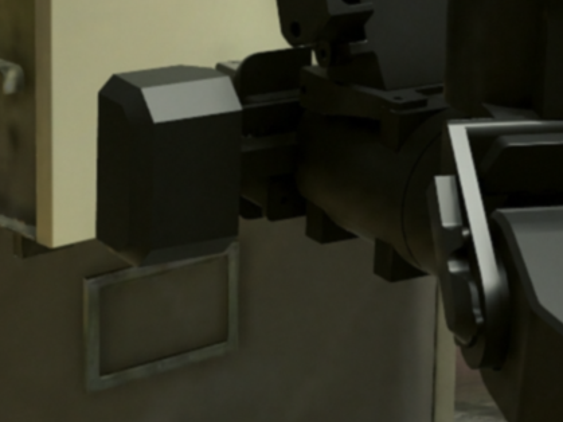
Using depth, how far is the spot at pixel 350,354 from the spot at pixel 39,31 in meters? Answer: 0.401
Looking at this photo, what's the depth of the spot at pixel 350,354 in meters? Answer: 1.344
Please compute the straight-line distance between the spot at pixel 89,203 and the spot at pixel 250,276. Use meters. Answer: 0.285
Could you estimate how far the spot at pixel 39,31 is from the camera in meters? Answer: 0.985
How far off is the spot at pixel 0,149 from whoever took this picture in meters? Answer: 1.032
Depth of the spot at pixel 89,203 from the viewer in meters? Answer: 1.010
Camera-wise, the spot at pixel 24,200 or the spot at pixel 250,276, which is closer? Answer: spot at pixel 24,200
